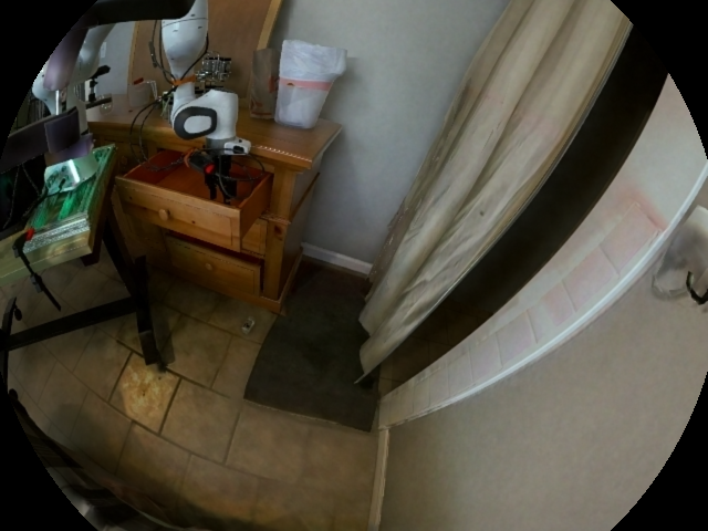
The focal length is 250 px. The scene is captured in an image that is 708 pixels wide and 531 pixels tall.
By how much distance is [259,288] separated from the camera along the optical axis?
3.725ft

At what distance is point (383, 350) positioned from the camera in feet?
3.17

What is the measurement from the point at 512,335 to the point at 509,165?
1.270 feet

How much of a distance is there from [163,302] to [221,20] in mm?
1420

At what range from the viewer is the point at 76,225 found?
1.146ft

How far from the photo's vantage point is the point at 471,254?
1.881 ft

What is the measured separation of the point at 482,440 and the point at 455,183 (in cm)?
72.9

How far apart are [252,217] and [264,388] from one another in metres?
0.75

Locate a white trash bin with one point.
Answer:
[295,95]

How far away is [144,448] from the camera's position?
0.60 meters

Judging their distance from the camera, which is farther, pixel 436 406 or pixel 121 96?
pixel 121 96

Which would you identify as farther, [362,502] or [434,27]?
[362,502]

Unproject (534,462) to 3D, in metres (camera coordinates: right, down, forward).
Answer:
(0.350, 0.382, 0.296)

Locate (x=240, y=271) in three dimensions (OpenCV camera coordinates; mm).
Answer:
(-507, 27, 1061)

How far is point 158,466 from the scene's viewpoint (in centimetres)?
58.3

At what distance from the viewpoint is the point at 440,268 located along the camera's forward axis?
67.8 cm

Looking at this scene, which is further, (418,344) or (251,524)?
(418,344)

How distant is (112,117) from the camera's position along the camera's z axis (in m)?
0.60
